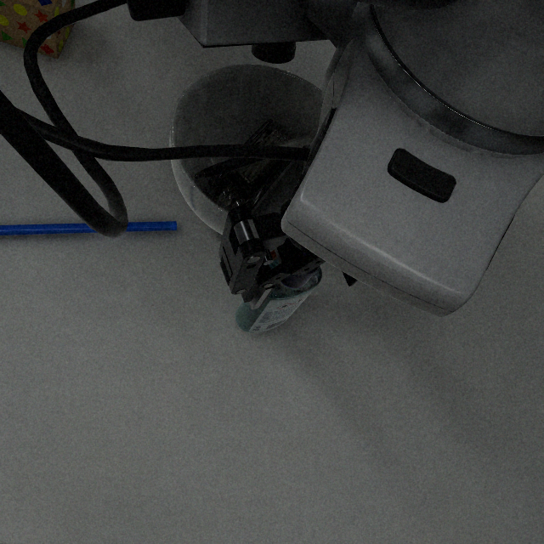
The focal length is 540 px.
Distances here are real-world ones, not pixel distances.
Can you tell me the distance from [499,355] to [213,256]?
274 millimetres

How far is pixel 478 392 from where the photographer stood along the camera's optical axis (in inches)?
18.44

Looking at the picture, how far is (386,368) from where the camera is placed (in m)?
0.454

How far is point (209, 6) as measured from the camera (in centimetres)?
21.1

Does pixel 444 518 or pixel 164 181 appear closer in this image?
pixel 444 518

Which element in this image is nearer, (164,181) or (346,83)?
(346,83)

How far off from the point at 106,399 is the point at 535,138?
32.7 centimetres

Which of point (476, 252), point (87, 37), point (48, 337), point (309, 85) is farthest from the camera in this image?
point (87, 37)

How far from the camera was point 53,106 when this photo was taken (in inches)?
7.42

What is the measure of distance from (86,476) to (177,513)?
0.067 m

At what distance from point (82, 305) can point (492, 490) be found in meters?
0.358

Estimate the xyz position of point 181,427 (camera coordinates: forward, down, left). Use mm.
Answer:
(392, 113, 66)

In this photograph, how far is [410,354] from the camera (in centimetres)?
46.6

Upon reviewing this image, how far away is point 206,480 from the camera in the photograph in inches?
15.04

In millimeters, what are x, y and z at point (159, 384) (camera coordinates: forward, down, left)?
(400, 84, 84)

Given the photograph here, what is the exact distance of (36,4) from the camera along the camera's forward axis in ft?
1.458

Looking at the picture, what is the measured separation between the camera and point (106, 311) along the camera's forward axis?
41.2cm
